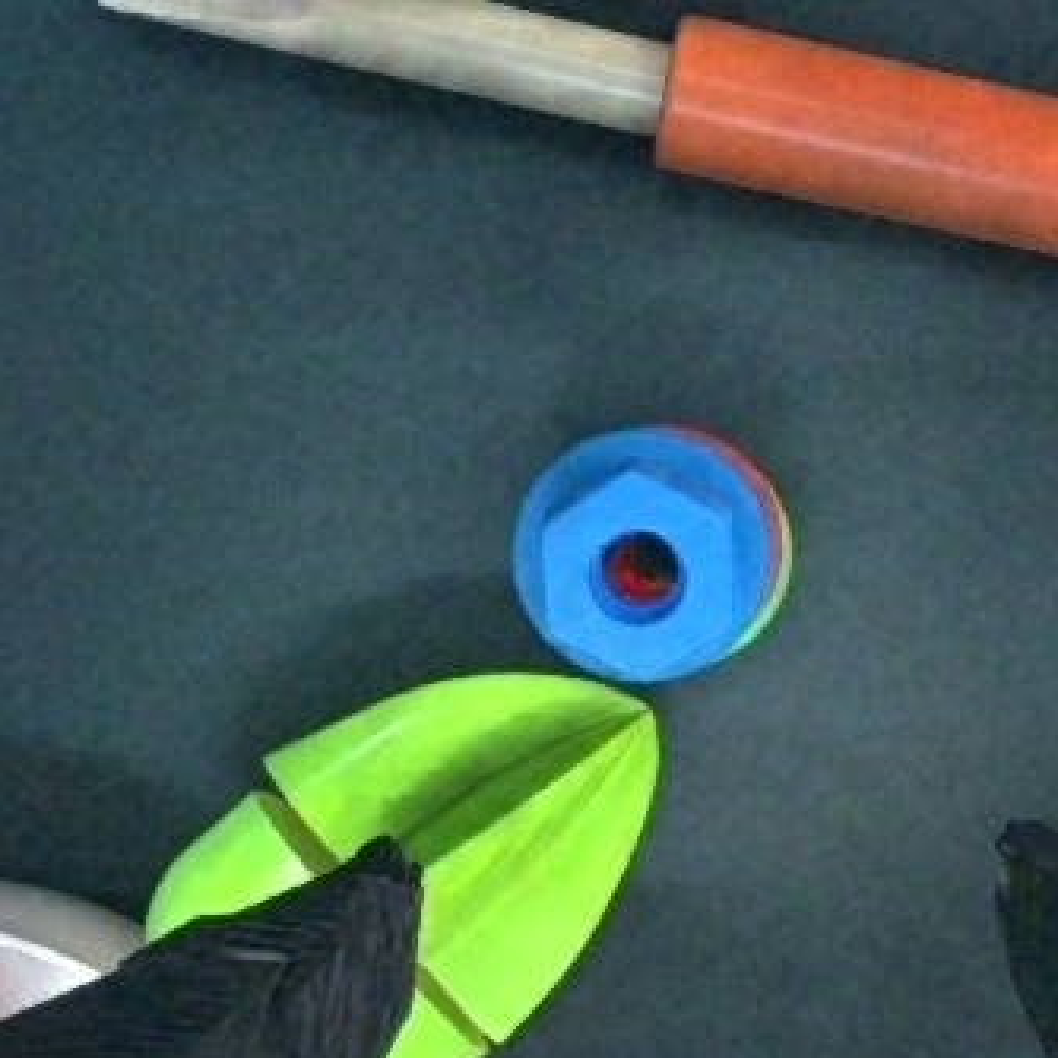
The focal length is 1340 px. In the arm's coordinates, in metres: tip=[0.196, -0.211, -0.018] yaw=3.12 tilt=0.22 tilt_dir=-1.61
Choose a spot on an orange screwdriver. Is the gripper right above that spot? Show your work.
Orange screwdriver: at (733, 109)
Going straight down, the gripper lands at: (711, 660)
Gap right in the picture ≈ 0.003 m
Gap up in the picture ≈ 0.072 m
Picture right, in the arm's axes = (cos(yaw), sin(yaw)) = (cos(3.12), sin(3.12)) = (-1.000, 0.022)
Picture up, in the arm's axes = (-sin(yaw), cos(yaw)) = (-0.022, -1.000)
Move = gap right · picture right + gap up · picture up = 0.003 · (-1.000, 0.022) + 0.072 · (-0.022, -1.000) = (-0.005, -0.072) m
Target = tip + move = (0.196, -0.211) + (-0.005, -0.072) = (0.191, -0.283) m
Length of the move = √((-0.005)² + (-0.072)²) = 0.072 m
Lined up (within 0.02 m)? 0.072 ≥ 0.02, so no
